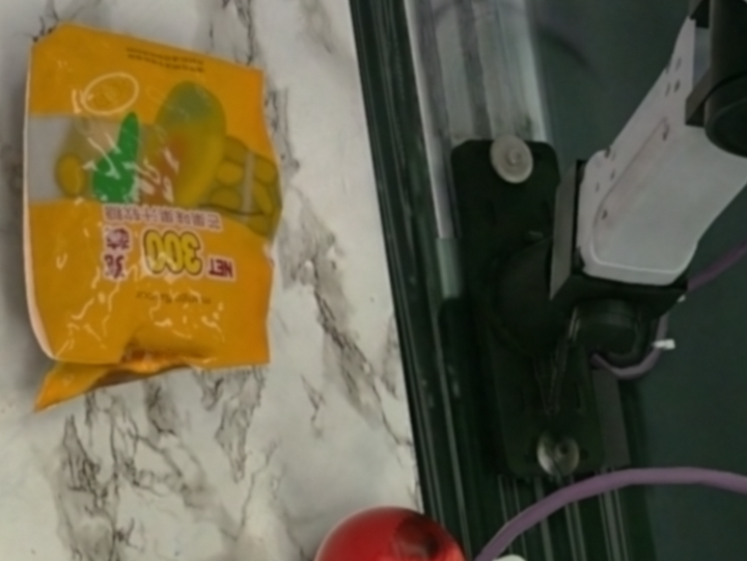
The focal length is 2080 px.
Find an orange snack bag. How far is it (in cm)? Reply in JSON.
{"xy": [117, 248], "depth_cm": 102.8}
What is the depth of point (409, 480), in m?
1.18
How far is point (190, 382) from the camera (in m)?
1.12
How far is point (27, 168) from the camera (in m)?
1.04
